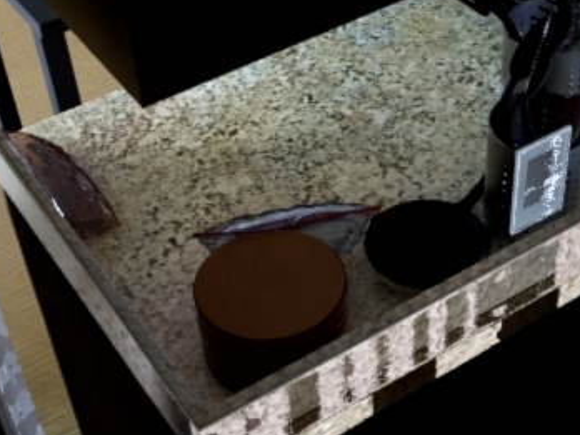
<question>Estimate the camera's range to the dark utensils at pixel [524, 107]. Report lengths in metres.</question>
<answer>1.24 m</answer>
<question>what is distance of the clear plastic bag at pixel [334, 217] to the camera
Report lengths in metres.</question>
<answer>1.28 m</answer>
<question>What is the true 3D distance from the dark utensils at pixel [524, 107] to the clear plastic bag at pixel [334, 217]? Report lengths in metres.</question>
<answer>0.24 m</answer>
